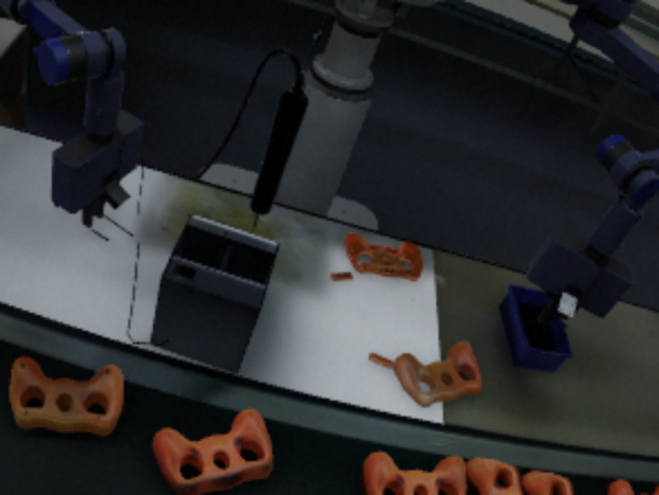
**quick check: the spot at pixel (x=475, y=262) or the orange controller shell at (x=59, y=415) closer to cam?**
orange controller shell at (x=59, y=415)

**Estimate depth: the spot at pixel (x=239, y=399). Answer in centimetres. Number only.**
78.5

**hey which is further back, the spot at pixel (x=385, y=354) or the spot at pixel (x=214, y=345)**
spot at pixel (x=385, y=354)

